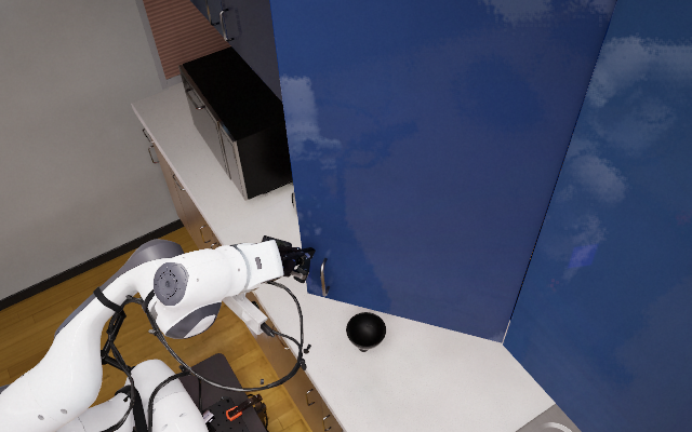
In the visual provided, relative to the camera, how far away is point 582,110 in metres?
0.83

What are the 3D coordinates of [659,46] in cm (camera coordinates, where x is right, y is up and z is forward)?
(34.1, 18.4, 68.6)

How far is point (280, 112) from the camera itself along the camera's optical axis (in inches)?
85.76

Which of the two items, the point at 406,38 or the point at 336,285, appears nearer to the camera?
the point at 406,38

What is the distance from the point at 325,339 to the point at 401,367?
0.25 metres

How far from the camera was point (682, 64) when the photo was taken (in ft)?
2.20

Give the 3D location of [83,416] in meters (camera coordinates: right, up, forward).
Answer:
(-0.518, -0.396, 1.244)

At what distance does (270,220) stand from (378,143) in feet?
4.42

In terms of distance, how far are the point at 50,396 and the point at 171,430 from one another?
355 millimetres

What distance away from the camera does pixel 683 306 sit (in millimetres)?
822

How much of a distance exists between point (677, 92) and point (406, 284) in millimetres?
676

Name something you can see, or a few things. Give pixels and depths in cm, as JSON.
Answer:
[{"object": "low door", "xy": [170, 181], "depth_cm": 299.8}, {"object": "black bowl", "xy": [369, 333], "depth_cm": 197.0}]

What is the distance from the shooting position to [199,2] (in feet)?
6.96

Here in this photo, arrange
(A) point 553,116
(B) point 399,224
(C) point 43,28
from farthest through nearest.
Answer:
1. (C) point 43,28
2. (B) point 399,224
3. (A) point 553,116

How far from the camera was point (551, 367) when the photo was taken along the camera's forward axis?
117.8 cm

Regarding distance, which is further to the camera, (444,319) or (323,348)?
(323,348)

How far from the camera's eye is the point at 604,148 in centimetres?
82.0

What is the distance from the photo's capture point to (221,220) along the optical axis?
2296mm
